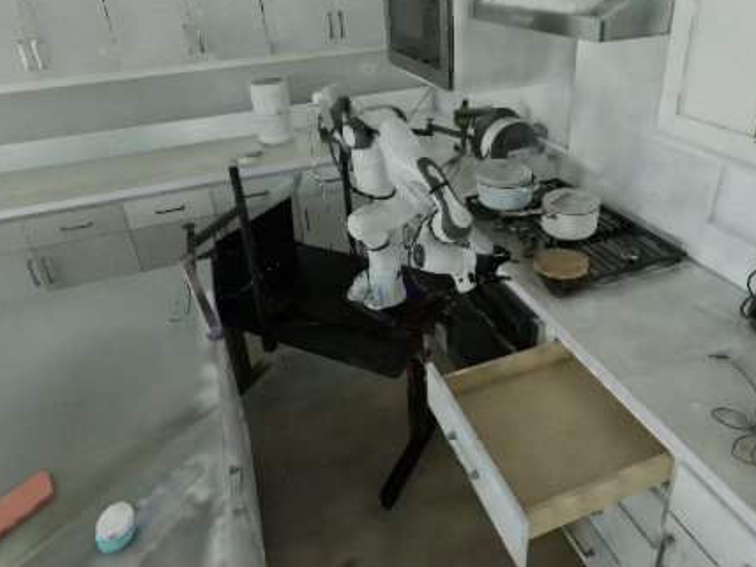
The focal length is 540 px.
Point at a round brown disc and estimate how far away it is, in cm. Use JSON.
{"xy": [576, 264], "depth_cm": 176.4}
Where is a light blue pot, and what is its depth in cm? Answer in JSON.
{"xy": [500, 198], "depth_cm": 214.3}
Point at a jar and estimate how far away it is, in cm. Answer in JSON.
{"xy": [115, 536], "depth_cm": 101.8}
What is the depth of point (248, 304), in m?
2.059
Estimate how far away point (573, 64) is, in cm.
225.6
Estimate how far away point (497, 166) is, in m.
2.268
